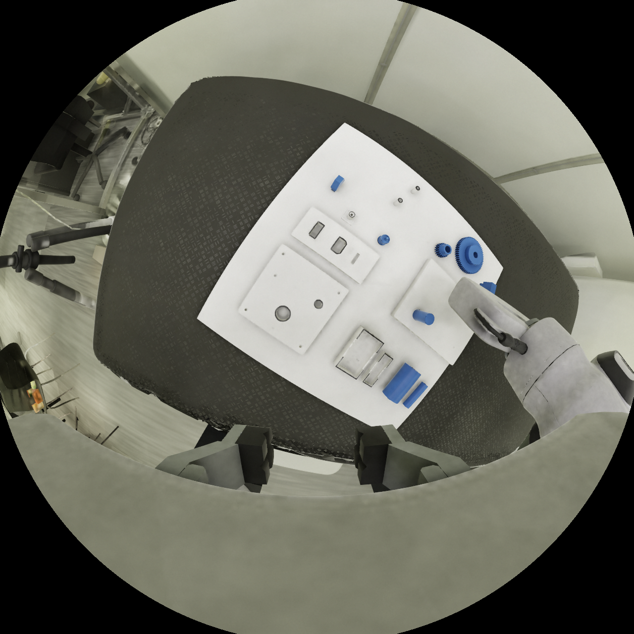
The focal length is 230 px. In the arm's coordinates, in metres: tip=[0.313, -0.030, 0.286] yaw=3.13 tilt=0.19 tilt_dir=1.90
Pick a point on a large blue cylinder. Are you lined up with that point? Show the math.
Large blue cylinder: pixel (409, 375)
Where the gripper would land: (304, 326)
Error right in the picture ≈ 0.152 m
Error up in the picture ≈ -0.070 m
Picture right, in the arm's axes = (cos(yaw), sin(yaw)) = (cos(3.13), sin(3.13)) = (-1.000, 0.012)
Picture up, in the arm's axes = (-sin(yaw), cos(yaw)) = (-0.012, -1.000)
Move = error right · picture right + error up · picture up = 0.152 · (-1.000, 0.012) + (-0.070) · (-0.012, -1.000) = (-0.151, 0.072) m
Target = tip + move = (0.313, -0.030) + (-0.151, 0.072) = (0.162, 0.042) m
Length of the move = √((-0.151)² + 0.072²) = 0.167 m
Lined up (within 0.02 m)? 0.167 ≥ 0.02, so no
